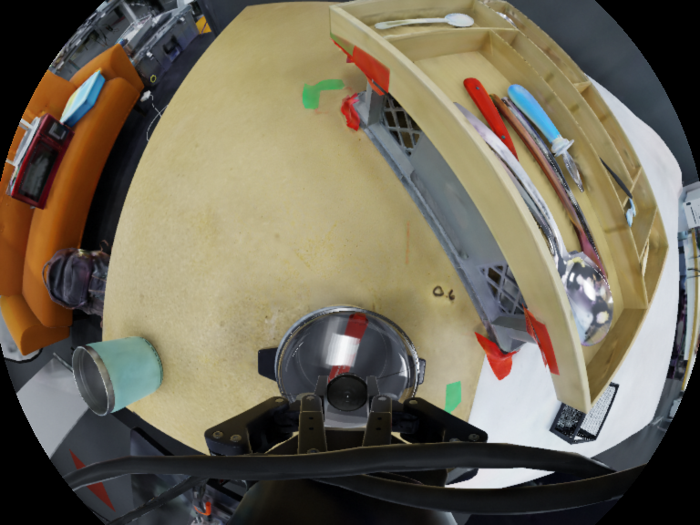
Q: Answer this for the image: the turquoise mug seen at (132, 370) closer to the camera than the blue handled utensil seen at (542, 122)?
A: No.
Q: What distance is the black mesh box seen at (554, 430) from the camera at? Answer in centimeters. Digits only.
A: 24.2
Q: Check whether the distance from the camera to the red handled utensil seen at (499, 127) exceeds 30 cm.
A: No.
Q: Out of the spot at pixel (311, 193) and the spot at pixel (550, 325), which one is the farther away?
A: spot at pixel (311, 193)
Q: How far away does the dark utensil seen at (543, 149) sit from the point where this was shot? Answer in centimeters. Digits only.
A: 16.5
